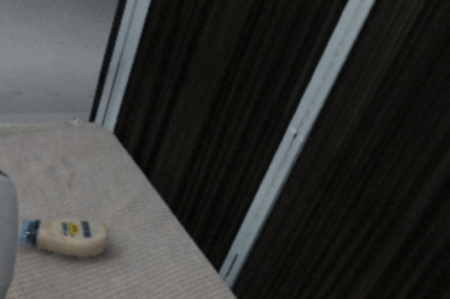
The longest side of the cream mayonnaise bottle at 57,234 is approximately 15 centimetres.
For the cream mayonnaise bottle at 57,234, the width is 6 centimetres.
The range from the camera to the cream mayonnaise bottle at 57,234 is 82 centimetres.
